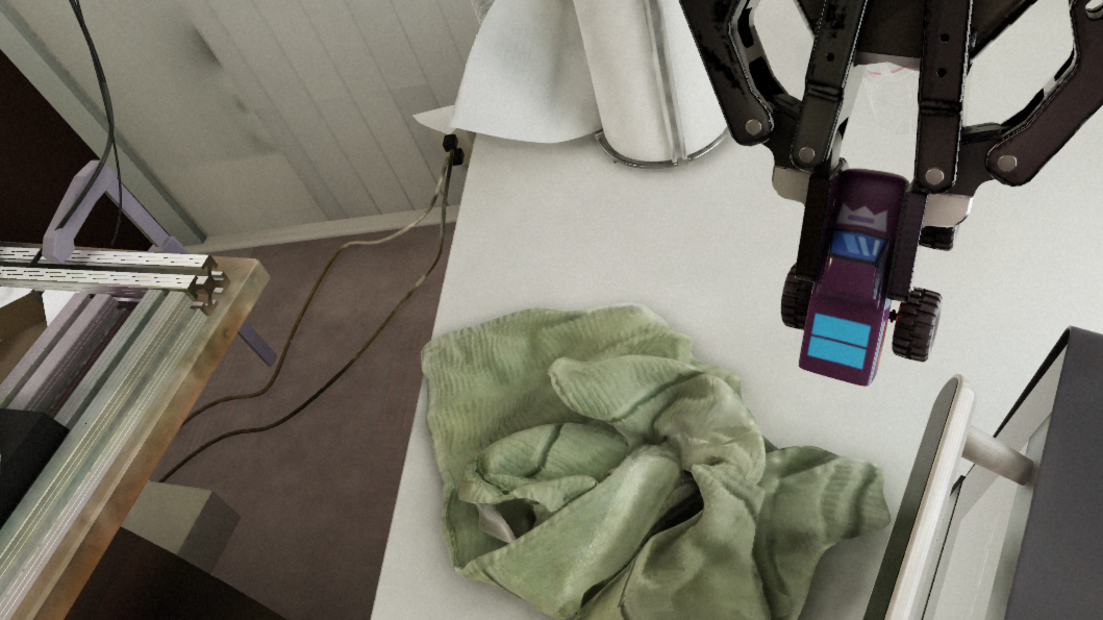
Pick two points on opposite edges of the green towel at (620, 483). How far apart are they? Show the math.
Actual span: about 19.9 cm
Opposite edges: (531, 606), (708, 363)
Apparent span = sqrt((708 - 531)^2 + (606 - 363)^2) = 301 px
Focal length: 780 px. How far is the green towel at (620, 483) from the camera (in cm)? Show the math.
Depth = focal length * actual span / apparent span = 780 * 19.9 / 301 = 51.6 cm
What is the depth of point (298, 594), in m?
1.303
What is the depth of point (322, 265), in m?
1.820
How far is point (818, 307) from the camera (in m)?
0.260
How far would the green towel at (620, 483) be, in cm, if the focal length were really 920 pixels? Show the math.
Depth = focal length * actual span / apparent span = 920 * 19.9 / 301 = 60.8 cm
